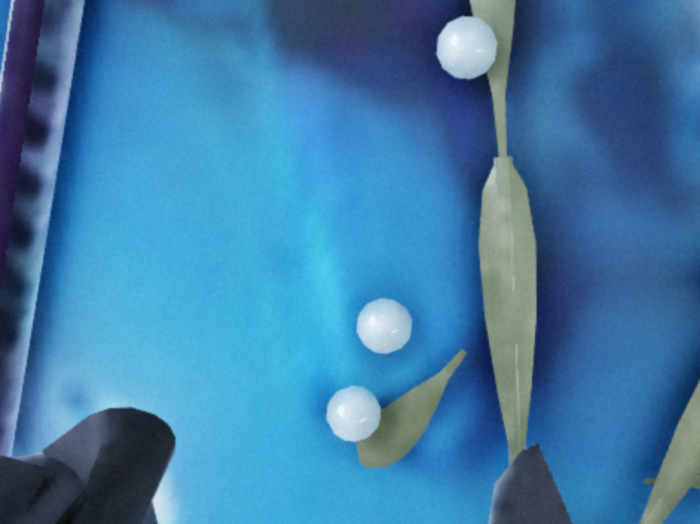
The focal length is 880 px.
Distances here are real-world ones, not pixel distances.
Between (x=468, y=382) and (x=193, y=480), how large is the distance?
0.057 metres

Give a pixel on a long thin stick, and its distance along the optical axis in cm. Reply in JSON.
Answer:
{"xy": [6, 233], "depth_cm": 15.2}

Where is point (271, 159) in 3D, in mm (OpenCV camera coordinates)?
(-14, -18, 158)

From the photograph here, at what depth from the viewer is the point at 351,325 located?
0.540 feet

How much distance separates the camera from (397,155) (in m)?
0.157

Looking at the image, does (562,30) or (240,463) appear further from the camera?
(240,463)

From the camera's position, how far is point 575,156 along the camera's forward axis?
15.5 cm

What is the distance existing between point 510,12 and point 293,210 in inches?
2.00

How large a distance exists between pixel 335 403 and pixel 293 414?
11mm

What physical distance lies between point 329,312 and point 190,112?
4.4cm

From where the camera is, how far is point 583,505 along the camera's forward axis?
0.171 m

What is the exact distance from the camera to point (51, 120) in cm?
15.0

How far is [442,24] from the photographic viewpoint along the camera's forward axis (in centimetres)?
15.1

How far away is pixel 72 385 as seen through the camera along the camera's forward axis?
0.557 feet

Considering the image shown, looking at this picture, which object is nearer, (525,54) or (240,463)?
(525,54)

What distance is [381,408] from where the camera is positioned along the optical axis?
168mm

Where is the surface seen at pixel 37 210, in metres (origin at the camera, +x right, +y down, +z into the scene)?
(-0.053, -0.009, 0.153)
